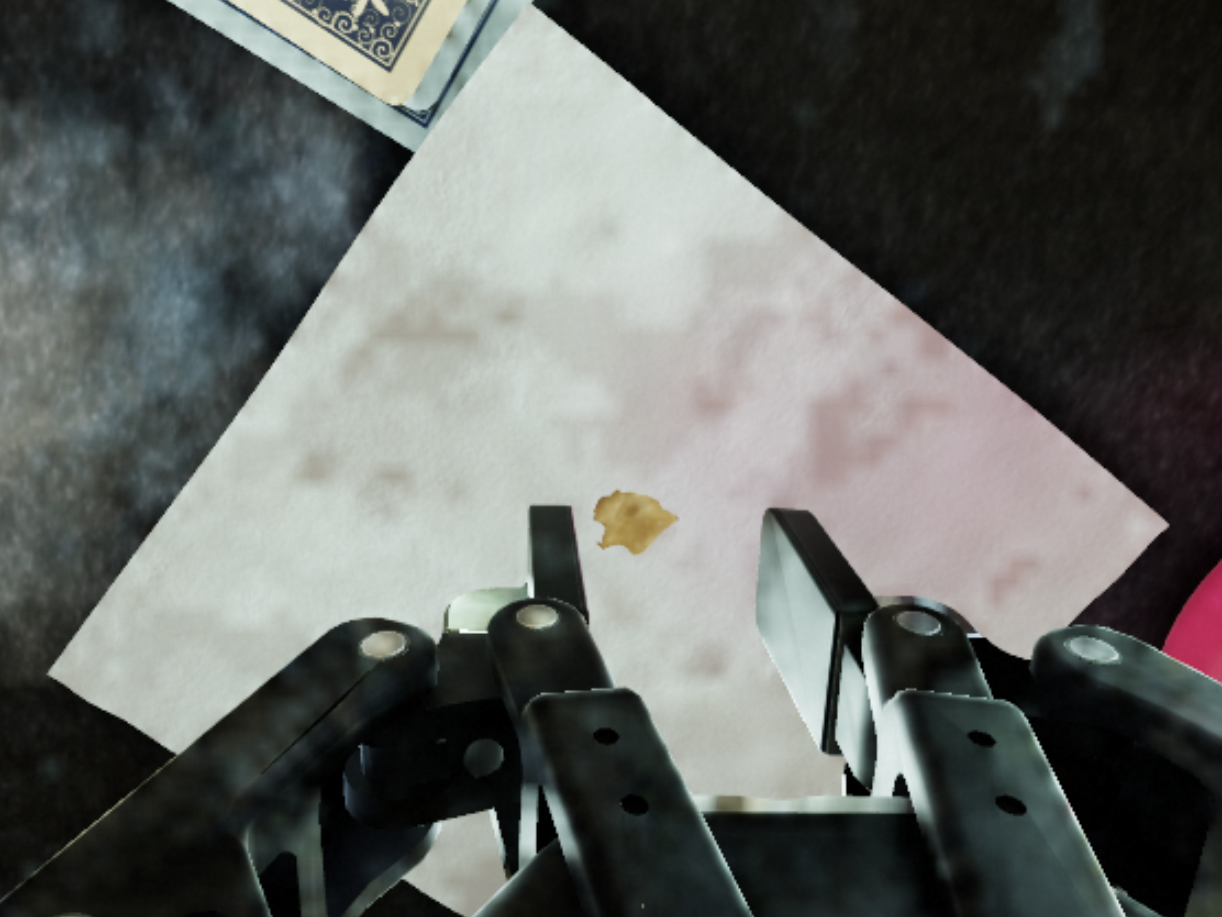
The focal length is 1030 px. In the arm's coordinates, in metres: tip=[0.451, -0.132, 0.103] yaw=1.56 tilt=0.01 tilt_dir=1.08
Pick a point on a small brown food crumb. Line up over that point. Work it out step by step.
Small brown food crumb: at (627, 531)
Going straight down, the gripper lands at: (642, 484)
Error right in the picture ≈ -0.003 m
Error up in the picture ≈ -0.010 m
Picture right, in the arm's axes = (cos(yaw), sin(yaw)) = (cos(1.56), sin(1.56)) = (0.011, 1.000)
Picture up, in the arm's axes = (-sin(yaw), cos(yaw)) = (-1.000, 0.011)
Move = error right * picture right + error up * picture up = -0.003 * (0.011, 1.000) + (-0.010) * (-1.000, 0.011) = (0.010, -0.003) m
New position = tip + move = (0.451, -0.132) + (0.010, -0.003) = (0.461, -0.135) m
Length of the move = sqrt(0.010^2 + (-0.003)^2) = 0.010 m
Lined up to begin with (within 0.02 m)? 0.010 < 0.02, so yes
